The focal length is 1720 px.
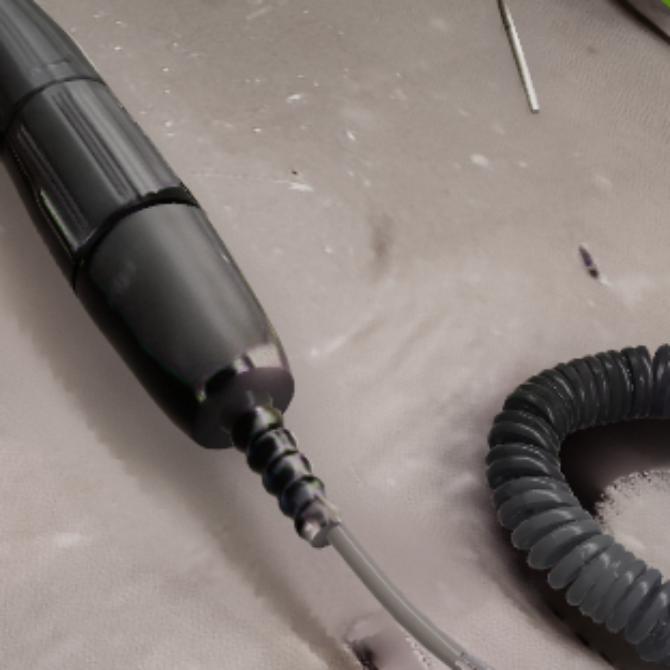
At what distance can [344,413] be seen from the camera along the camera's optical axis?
12.89 inches

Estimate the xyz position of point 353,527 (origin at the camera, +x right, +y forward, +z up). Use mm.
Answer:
(3, 310, -35)

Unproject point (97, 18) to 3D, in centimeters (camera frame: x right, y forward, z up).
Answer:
(-5.4, 39.6, 7.2)

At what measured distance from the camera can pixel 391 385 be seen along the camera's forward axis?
1.097 ft

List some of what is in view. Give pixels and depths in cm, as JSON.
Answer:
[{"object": "black dental handpiece", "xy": [56, 95], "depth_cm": 33.6}]

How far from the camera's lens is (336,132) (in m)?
0.383

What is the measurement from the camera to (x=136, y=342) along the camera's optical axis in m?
0.306

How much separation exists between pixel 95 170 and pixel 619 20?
0.547 ft

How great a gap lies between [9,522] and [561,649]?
9.8 cm

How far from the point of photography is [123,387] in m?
0.323

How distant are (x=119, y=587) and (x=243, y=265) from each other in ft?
0.270

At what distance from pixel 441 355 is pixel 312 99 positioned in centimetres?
7.9

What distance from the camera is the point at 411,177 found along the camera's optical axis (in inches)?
14.84

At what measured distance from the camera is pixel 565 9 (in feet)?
1.410

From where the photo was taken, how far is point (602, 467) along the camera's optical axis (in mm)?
329
